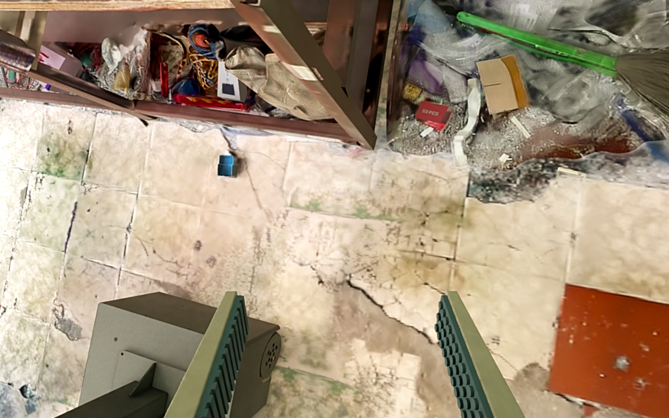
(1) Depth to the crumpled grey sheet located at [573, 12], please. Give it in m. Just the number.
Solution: 1.039
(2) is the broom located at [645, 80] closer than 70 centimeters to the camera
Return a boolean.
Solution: false
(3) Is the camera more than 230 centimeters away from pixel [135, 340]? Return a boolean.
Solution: false
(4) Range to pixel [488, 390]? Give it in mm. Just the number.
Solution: 108
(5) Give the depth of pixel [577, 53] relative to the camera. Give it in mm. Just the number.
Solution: 1013
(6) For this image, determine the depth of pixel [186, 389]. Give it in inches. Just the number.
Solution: 4.3
